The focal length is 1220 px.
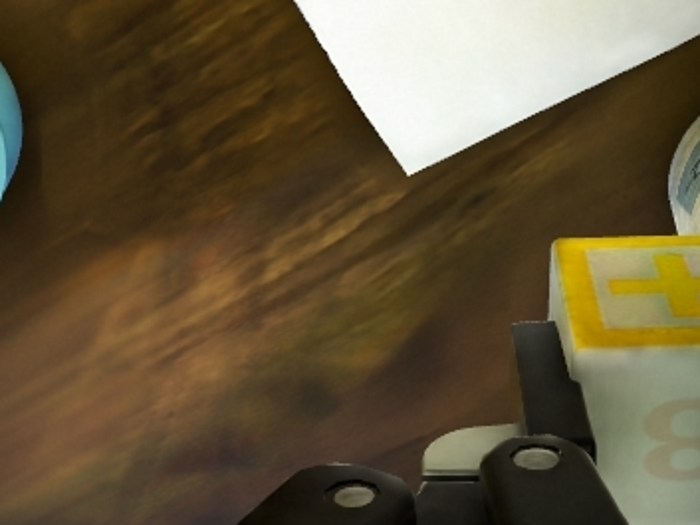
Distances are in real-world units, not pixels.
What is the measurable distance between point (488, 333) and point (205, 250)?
0.292 ft

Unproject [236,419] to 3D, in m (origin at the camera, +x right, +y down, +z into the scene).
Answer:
(-0.035, 0.049, 0.386)

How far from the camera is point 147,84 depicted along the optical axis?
0.328 meters

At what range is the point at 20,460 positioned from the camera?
394 millimetres

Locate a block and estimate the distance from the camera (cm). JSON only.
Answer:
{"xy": [697, 411], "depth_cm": 14.5}

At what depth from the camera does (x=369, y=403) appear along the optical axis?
383 millimetres

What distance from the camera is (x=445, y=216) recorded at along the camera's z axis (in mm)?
349

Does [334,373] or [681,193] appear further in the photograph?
[334,373]

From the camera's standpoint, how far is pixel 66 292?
14.25 inches

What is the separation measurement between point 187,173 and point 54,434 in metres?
0.103

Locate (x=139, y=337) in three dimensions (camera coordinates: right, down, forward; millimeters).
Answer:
(-63, 23, 370)

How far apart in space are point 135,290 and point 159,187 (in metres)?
0.035

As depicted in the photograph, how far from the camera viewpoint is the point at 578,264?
15.9cm

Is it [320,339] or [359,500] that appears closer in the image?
[359,500]

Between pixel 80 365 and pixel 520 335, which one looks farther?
pixel 80 365

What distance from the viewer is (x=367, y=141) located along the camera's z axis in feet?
1.104

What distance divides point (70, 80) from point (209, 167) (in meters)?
0.043

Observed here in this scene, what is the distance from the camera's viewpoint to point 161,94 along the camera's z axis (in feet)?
1.082
